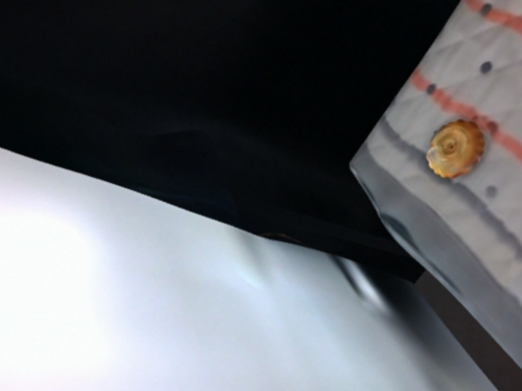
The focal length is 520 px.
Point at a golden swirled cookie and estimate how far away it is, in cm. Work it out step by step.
Pixel: (464, 149)
Endpoints: (449, 177), (463, 119)
Size in pixels = √((463 − 449)² + (177 − 119)²) = 60 px
Physical size ≈ 4.2 cm
Depth = focal length × physical size / size in pixels = 520 × 4.2 / 60 = 36.4 cm
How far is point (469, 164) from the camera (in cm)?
35.9
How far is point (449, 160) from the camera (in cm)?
36.5
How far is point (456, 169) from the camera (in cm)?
36.4
